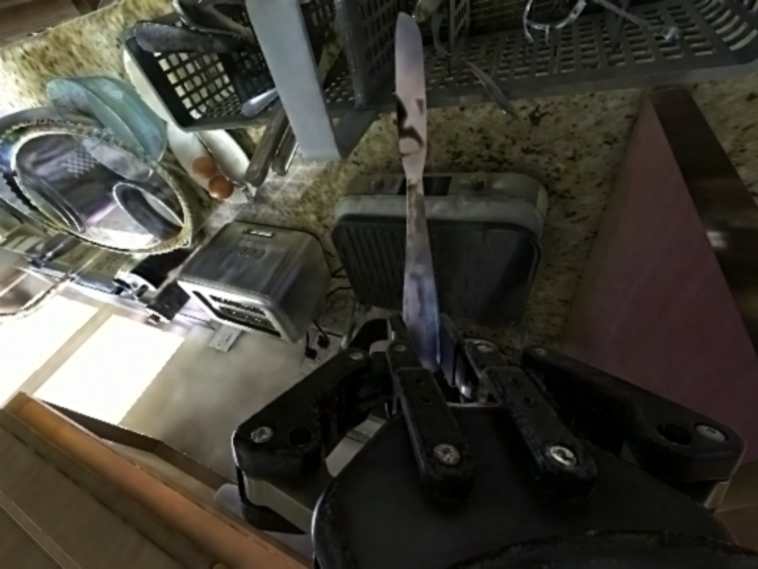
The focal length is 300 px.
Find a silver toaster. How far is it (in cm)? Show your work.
Location: (246, 261)
Opposite edges: (196, 255), (325, 296)
Size in the image = √((325 − 196)² + (296 − 255)²) = 135 px
Real size ≈ 28.7 cm
Depth = focal length × real size / size in the image = 300 × 28.7 / 135 = 63.8 cm
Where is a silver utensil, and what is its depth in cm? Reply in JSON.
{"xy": [416, 322], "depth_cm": 15.2}
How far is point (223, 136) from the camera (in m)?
0.513
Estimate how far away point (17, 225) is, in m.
1.348
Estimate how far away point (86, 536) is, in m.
0.289
